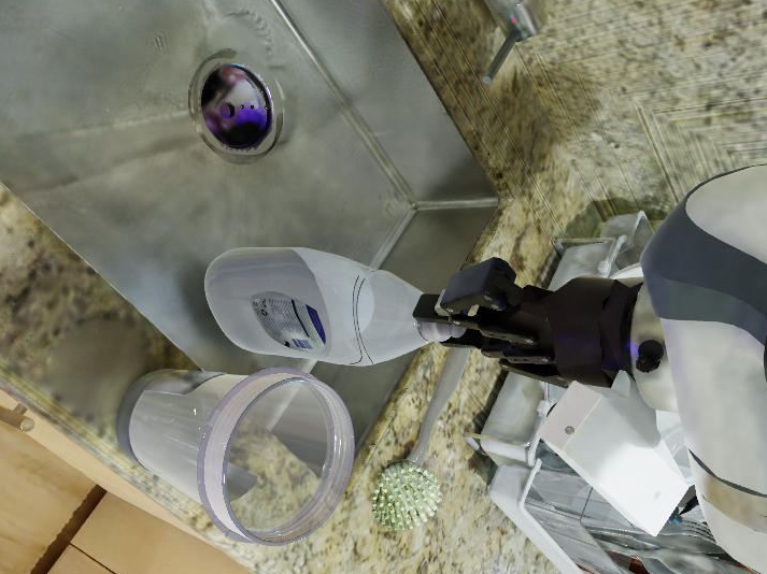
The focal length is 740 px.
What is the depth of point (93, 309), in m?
0.504
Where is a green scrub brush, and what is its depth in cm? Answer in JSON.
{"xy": [407, 479], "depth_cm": 70.7}
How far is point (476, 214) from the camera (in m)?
0.877
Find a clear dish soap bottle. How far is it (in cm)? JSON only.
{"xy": [357, 329], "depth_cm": 58.4}
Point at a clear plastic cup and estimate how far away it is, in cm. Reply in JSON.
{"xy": [301, 459], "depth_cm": 48.8}
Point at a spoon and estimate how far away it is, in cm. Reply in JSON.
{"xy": [687, 570], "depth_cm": 71.5}
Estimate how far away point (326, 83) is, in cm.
85.0
